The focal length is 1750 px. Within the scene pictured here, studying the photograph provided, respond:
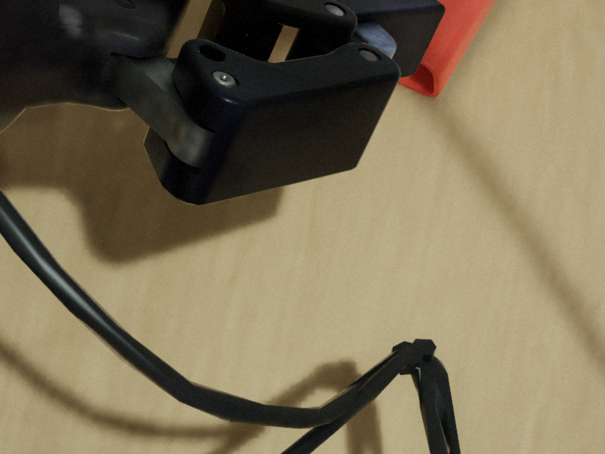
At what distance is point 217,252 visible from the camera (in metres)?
0.490

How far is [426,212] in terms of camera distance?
0.489 m

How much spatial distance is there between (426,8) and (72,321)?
0.445 feet

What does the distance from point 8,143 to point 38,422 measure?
0.088m

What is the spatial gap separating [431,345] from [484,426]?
7.2cm

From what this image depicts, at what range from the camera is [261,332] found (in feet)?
1.568

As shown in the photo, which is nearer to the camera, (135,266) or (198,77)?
(198,77)

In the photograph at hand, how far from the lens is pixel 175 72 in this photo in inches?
14.19

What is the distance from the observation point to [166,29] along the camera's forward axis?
368 mm

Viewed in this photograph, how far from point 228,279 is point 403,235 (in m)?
0.050

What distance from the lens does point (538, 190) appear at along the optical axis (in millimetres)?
488

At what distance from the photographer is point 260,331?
478 millimetres

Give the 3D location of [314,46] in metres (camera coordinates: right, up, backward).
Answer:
(0.003, 0.041, -0.397)

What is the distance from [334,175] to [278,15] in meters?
0.111

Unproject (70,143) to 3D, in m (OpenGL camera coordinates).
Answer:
(-0.068, 0.024, -0.509)

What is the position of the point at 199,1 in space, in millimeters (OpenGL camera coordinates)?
(-31, 68, -526)

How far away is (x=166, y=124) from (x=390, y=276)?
13.8 cm

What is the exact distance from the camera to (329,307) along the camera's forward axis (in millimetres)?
479

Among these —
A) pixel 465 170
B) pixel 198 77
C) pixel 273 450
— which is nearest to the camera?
pixel 198 77

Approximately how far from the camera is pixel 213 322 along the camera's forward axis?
1.576 feet

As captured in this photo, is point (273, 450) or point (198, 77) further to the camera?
point (273, 450)

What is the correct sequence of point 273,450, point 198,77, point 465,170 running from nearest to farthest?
point 198,77 → point 273,450 → point 465,170
